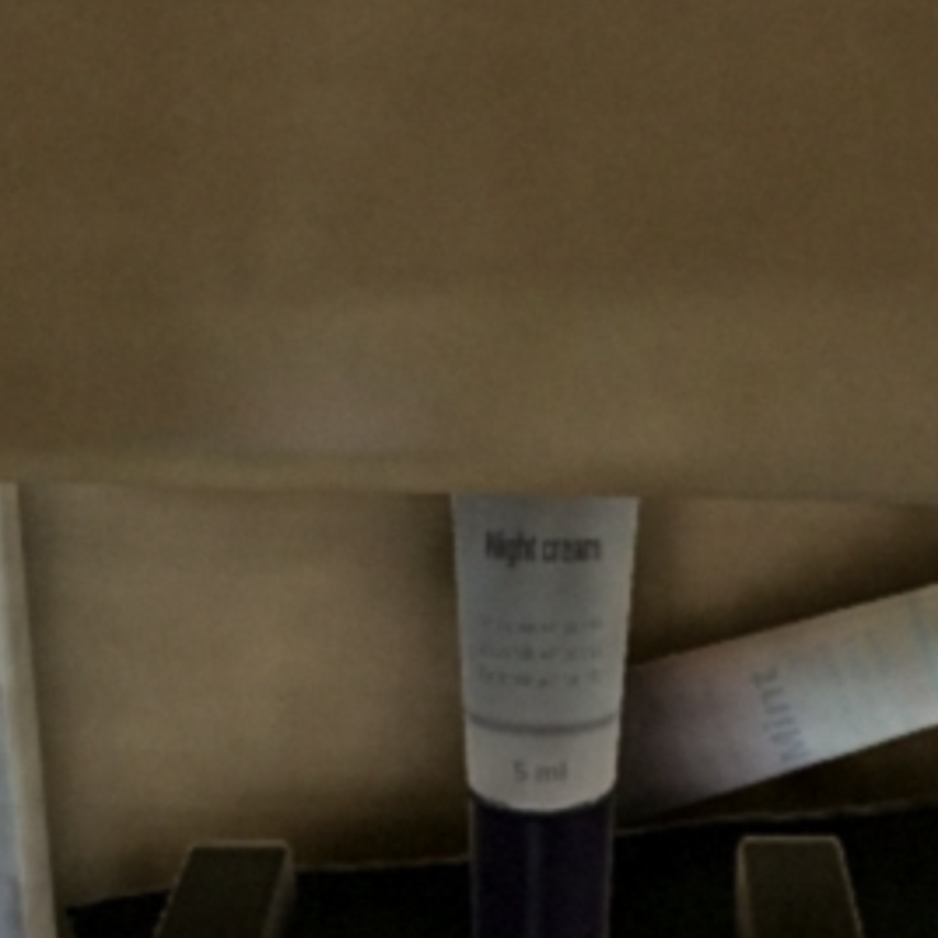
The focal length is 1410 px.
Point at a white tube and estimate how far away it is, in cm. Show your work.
Pixel: (904, 652)
Edges: (783, 627), (825, 758)
Apparent span = sqrt((825 - 783)^2 + (758 - 627)^2) = 138 px
Real span ≈ 1.7 cm
Distance from the camera = focal length * real span / apparent span = 1410 * 1.7 / 138 = 17.4 cm
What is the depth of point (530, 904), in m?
0.165
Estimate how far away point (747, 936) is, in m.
0.097
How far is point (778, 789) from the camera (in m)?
0.191
